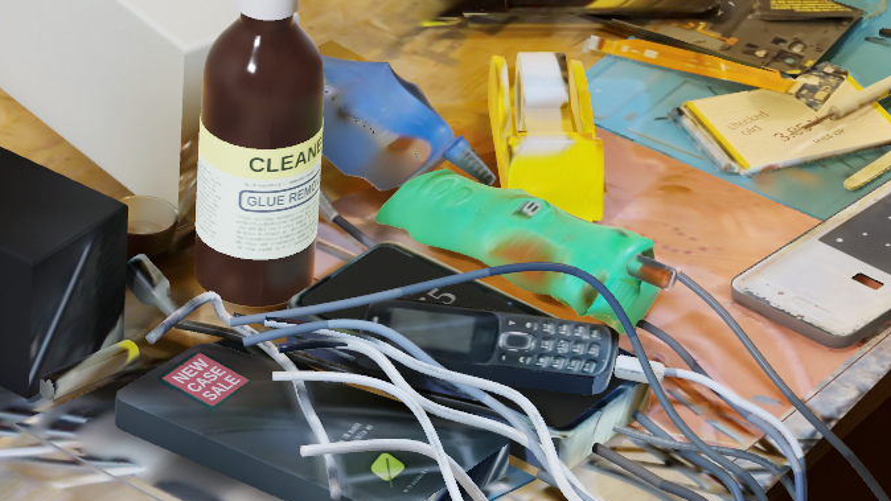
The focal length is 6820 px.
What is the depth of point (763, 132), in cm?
328.4
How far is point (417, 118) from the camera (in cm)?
318.9
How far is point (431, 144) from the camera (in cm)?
318.8
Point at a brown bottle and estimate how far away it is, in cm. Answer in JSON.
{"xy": [271, 243], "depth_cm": 311.2}
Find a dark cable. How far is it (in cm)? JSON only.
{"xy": [299, 313], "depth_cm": 302.8}
